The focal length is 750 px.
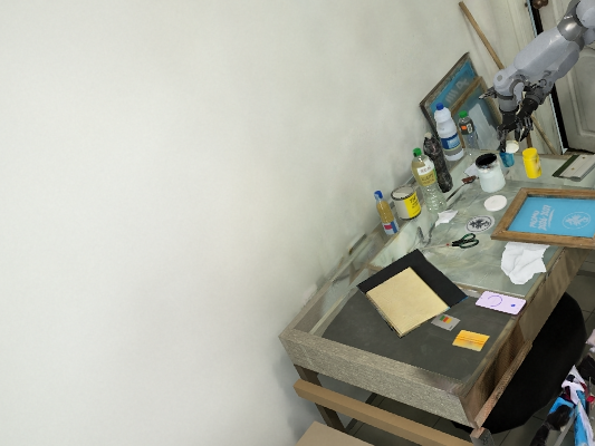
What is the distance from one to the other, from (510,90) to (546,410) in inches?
51.87

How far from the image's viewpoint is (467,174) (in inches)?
122.01

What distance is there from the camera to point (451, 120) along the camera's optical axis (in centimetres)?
313.6

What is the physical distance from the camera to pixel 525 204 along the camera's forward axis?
109.69 inches

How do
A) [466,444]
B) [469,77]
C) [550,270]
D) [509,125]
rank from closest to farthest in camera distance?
[466,444] → [550,270] → [509,125] → [469,77]

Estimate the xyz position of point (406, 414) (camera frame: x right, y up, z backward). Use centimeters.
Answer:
(48.1, -83.8, -327.3)

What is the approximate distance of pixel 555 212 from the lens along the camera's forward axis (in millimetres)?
2682

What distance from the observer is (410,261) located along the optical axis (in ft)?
9.074

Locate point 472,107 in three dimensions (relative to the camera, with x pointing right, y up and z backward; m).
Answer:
(0.834, 0.548, -3.540)

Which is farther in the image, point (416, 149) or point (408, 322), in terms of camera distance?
point (416, 149)

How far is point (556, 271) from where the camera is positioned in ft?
8.210

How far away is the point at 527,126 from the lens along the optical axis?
9.800 ft

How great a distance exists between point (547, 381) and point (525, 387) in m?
0.100

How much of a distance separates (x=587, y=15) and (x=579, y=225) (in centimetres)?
70.6

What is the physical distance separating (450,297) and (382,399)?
40.76 inches

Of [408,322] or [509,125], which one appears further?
[509,125]

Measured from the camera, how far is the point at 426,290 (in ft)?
8.519
